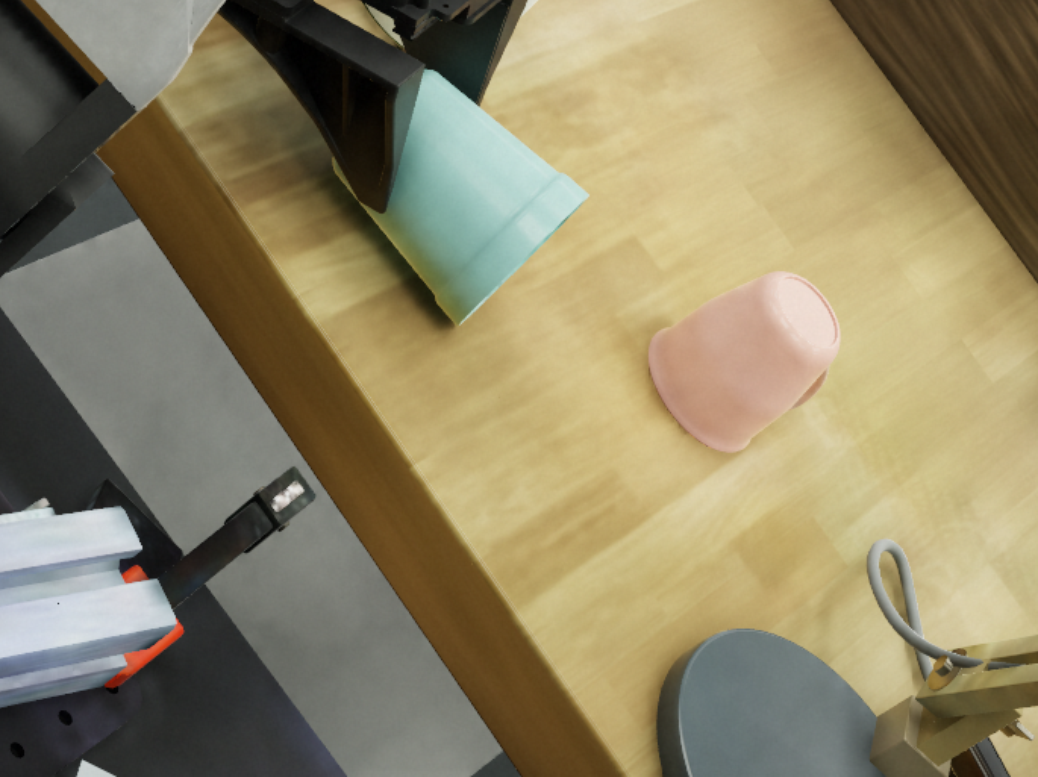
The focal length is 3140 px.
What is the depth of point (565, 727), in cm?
119.0
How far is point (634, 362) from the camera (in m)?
1.341
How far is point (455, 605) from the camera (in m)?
1.203
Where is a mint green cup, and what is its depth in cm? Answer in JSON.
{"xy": [478, 208], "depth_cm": 122.3}
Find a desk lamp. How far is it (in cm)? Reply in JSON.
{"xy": [775, 714], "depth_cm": 124.2}
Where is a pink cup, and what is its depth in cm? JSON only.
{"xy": [693, 365], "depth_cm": 132.9}
